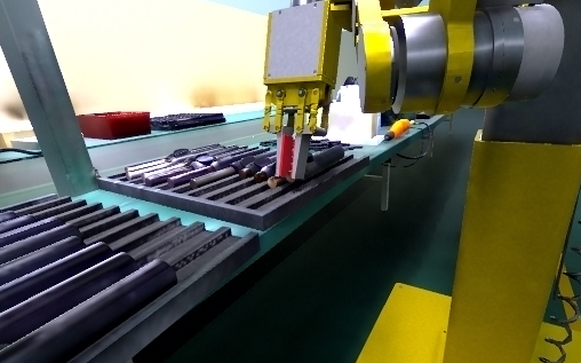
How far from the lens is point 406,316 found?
0.81m

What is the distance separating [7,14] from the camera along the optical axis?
44.5 cm

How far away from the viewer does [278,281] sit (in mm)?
1476

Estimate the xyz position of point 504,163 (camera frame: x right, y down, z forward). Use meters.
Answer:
(0.326, -0.027, 0.440)

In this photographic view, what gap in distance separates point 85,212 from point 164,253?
18.4cm

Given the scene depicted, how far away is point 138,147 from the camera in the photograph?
1005 mm

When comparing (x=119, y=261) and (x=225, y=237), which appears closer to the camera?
(x=119, y=261)

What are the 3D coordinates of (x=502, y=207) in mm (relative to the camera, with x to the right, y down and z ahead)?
(337, 42, 456)

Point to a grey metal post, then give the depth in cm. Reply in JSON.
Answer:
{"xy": [30, 75], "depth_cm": 46.7}

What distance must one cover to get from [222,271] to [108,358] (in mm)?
97

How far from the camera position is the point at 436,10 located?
0.24 m

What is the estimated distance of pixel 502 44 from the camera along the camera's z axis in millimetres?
216

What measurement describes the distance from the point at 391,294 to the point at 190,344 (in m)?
0.78

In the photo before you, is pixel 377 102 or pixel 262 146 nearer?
pixel 377 102

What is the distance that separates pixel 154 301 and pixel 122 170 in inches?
22.87

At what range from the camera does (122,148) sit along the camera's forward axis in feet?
3.28

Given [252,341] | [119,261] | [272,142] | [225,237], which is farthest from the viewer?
[252,341]

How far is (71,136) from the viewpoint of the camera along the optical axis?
516mm

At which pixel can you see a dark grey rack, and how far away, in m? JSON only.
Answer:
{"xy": [255, 204], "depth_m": 0.382}
